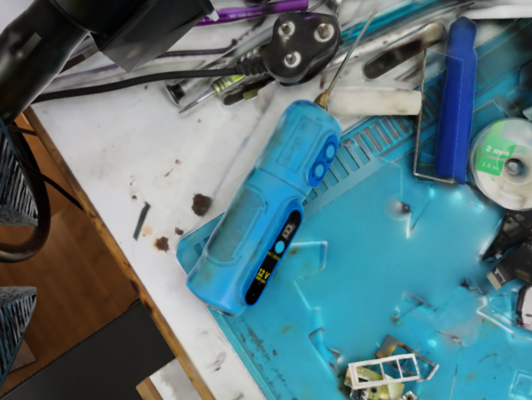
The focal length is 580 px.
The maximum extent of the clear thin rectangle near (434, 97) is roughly 2.8 inches.
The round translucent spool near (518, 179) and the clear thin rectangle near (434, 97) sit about 2.6 inches from each other.
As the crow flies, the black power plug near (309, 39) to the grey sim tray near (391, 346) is 7.1 inches.
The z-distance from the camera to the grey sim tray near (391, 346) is 13.2 inches.
